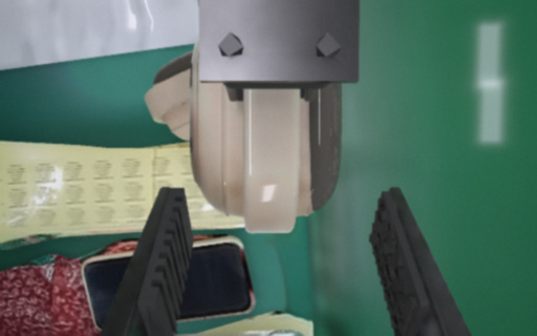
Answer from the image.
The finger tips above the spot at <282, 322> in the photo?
yes

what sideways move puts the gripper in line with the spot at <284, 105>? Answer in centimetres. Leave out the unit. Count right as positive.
0.2

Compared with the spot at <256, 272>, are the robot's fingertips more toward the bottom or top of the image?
top

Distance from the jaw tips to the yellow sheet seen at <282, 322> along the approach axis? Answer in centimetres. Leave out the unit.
13.4

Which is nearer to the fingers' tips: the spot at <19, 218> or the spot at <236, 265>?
spot at <236, 265>

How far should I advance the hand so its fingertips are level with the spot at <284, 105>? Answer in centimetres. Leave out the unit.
3.4

